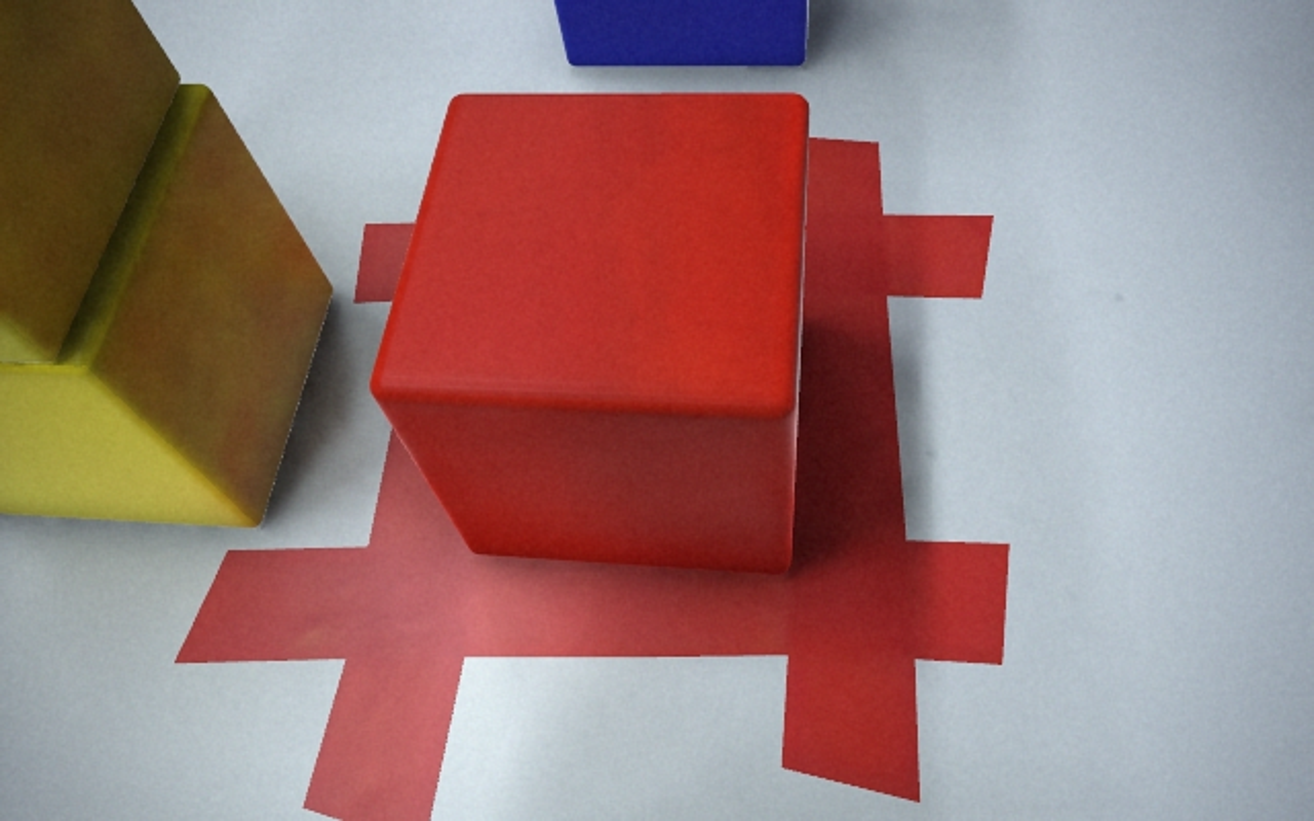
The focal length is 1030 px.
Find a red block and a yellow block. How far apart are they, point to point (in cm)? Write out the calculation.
Red block: at (604, 364), depth ≈ 11.7 cm
Yellow block: at (200, 329), depth ≈ 14.8 cm
Difference in the image plane ≈ 6.0 cm
Depth difference = 14.8 − 11.7 = 3.1 cm
Total distance = √(difference in the image plane² + depth difference²) = √(6.0² + 3.1²) = 6.8 cm
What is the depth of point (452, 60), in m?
0.22
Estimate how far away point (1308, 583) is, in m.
0.15
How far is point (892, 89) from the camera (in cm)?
20.3
